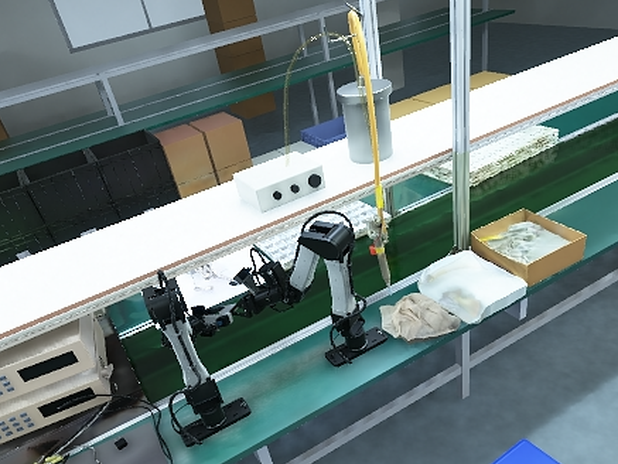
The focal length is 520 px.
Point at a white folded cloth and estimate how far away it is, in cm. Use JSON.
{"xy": [456, 289], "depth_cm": 171.5}
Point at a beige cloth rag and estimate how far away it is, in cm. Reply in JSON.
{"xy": [406, 314], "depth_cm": 165.1}
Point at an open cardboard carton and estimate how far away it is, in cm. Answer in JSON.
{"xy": [564, 256], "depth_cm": 175.5}
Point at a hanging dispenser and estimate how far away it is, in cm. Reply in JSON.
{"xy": [371, 225], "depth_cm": 161.1}
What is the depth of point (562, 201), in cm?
214.7
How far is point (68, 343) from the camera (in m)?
1.362
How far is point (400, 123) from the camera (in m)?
2.000
